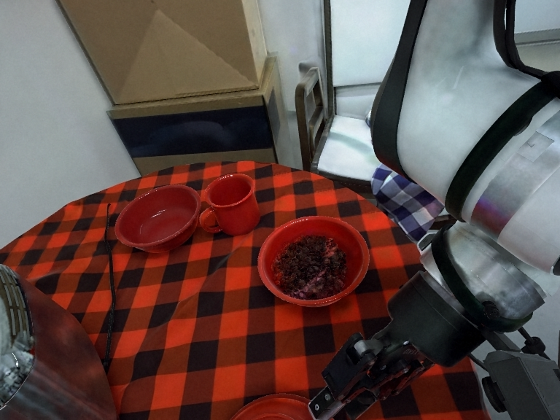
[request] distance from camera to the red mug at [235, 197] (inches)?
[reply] 26.3 inches
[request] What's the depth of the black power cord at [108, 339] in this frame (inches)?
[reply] 20.1 inches
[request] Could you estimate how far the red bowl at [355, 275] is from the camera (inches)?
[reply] 19.7 inches
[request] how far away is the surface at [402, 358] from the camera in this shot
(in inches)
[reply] 12.0 inches
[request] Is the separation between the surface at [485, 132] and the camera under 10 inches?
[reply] yes
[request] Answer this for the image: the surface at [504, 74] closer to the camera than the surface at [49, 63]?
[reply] yes
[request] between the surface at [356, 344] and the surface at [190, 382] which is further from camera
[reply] the surface at [190, 382]
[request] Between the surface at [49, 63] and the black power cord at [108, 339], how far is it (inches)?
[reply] 33.2 inches
